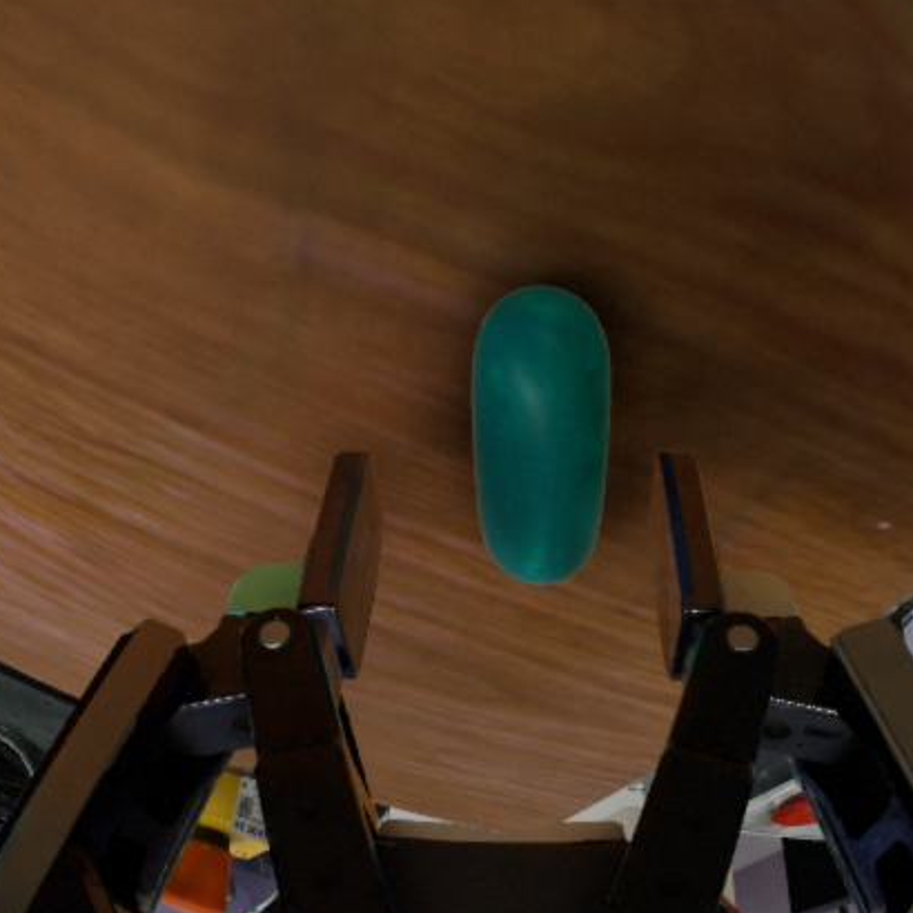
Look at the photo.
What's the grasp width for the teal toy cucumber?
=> 24 millimeters
